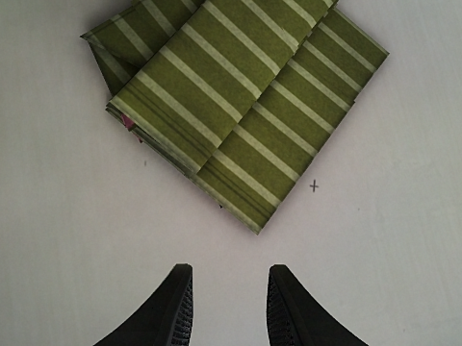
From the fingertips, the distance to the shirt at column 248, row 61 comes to 19 cm.
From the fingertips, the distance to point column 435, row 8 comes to 36 cm.
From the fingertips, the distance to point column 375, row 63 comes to 26 cm.
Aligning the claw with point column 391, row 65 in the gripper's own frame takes 15 cm right and 8 cm up.
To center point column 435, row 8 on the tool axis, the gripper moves 21 cm right and 14 cm up.
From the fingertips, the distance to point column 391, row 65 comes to 28 cm.
